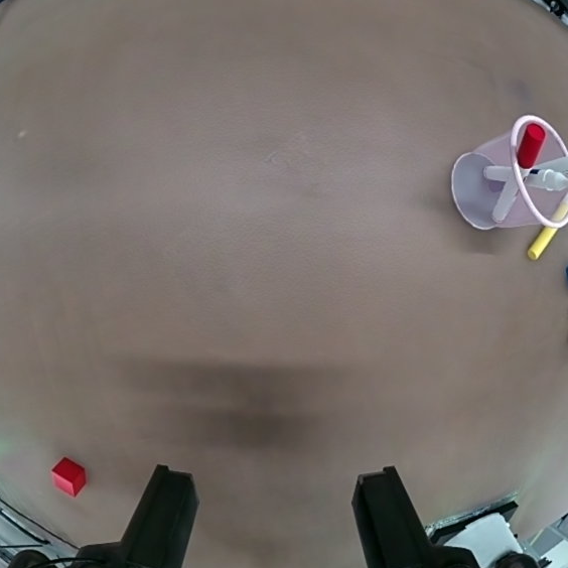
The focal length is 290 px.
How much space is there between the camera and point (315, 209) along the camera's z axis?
9.29 inches

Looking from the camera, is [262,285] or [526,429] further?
[526,429]

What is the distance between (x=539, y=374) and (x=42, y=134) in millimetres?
682

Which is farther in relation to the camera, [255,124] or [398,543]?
[255,124]

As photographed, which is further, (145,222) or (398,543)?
(145,222)

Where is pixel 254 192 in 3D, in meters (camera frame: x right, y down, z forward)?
(-0.025, -0.076, 0.233)

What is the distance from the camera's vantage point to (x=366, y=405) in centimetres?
25.6

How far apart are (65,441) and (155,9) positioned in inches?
21.48

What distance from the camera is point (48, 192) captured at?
0.740 ft

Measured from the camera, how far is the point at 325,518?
0.27 meters

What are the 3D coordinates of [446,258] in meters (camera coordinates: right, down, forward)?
(0.154, -0.023, 0.243)

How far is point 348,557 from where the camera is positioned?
0.944ft

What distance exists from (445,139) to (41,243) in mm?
434

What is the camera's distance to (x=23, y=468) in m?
0.27

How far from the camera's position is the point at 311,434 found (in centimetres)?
25.8

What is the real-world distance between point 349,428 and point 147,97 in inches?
15.16

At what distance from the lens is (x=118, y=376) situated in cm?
24.8
